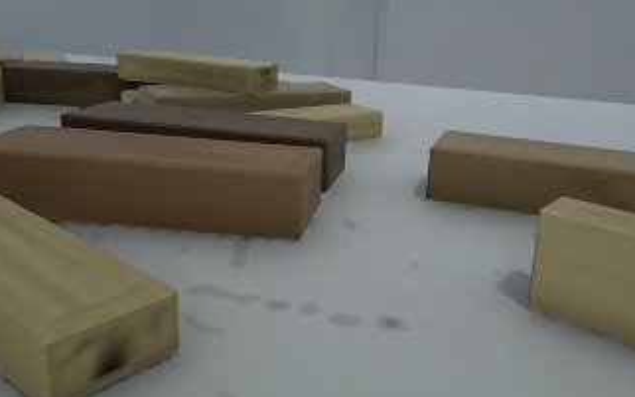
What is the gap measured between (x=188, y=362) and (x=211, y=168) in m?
0.044

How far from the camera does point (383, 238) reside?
121mm

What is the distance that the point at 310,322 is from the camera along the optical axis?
0.297ft

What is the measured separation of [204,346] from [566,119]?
215 mm

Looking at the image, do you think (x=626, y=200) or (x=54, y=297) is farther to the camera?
(x=626, y=200)

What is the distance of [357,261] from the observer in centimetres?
11.1

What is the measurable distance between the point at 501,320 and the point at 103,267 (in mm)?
57

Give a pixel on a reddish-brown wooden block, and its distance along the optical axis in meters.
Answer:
[156,176], 0.119 meters

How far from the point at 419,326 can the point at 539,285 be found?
0.066 ft

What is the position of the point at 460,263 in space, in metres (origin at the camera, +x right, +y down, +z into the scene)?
(0.027, 0.012, 0.110)

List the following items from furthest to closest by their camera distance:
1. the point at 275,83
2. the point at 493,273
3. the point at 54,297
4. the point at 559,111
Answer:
the point at 559,111, the point at 275,83, the point at 493,273, the point at 54,297

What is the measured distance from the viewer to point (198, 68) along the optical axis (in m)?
0.200

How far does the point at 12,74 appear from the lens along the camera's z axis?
0.229 meters

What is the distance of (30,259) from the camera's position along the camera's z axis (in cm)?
8.8

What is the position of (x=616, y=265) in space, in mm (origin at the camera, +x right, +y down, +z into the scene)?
(43, 10, 82)

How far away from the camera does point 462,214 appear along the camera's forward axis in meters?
0.135

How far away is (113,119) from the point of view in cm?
15.3

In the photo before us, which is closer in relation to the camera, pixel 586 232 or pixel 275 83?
pixel 586 232
